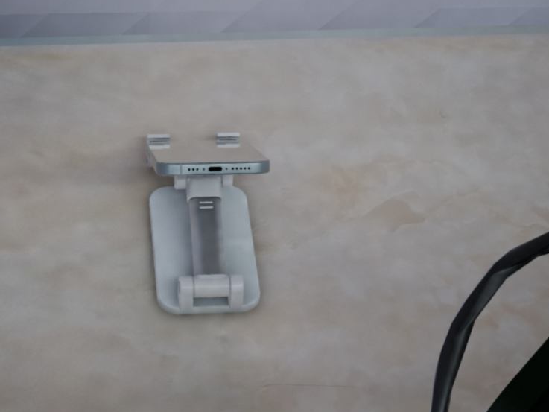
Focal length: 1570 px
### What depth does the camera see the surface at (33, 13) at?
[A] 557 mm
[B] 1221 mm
B

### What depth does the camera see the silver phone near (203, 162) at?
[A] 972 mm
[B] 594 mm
A

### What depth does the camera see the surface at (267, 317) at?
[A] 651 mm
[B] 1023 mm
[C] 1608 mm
B

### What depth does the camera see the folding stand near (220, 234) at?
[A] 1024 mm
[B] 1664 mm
A

